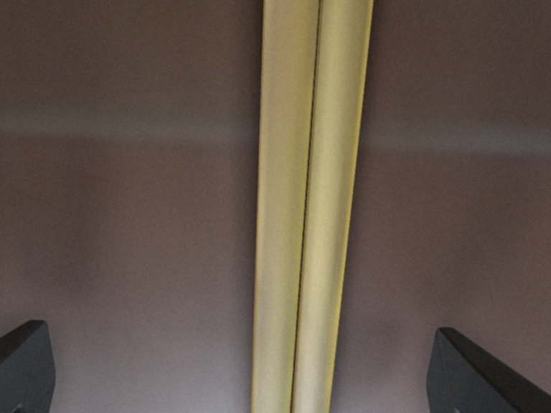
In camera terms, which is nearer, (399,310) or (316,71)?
(316,71)

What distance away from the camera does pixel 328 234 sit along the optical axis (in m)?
0.106

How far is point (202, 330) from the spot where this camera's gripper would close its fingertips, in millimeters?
10

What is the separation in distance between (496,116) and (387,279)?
0.113 feet

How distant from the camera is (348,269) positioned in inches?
4.53

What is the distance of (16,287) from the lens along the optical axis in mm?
117

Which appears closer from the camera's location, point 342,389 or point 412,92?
point 412,92

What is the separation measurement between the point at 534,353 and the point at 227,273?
62 mm

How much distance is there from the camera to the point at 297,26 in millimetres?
90

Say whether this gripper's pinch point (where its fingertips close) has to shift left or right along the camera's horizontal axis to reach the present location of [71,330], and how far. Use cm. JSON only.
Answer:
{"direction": "left", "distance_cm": 3.3}

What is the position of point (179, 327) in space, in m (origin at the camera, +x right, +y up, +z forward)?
(-0.018, -0.023, 0.121)

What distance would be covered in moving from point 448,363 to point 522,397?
23mm

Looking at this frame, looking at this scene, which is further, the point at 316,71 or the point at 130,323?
the point at 130,323

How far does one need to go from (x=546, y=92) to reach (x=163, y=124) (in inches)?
2.35

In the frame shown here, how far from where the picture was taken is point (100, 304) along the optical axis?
0.389ft

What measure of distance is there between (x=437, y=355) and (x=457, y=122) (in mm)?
41

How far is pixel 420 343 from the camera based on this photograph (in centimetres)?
12.3

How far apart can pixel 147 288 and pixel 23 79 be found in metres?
0.042

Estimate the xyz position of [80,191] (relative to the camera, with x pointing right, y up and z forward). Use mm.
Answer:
(-32, 3, 107)

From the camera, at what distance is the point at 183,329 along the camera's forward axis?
0.122m

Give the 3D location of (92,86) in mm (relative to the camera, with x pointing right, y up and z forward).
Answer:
(-28, 18, 99)

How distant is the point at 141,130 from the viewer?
0.102 meters

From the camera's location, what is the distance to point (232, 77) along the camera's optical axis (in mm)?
98

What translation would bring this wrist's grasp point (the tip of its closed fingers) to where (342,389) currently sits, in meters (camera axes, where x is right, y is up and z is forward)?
(0.019, -0.011, 0.013)
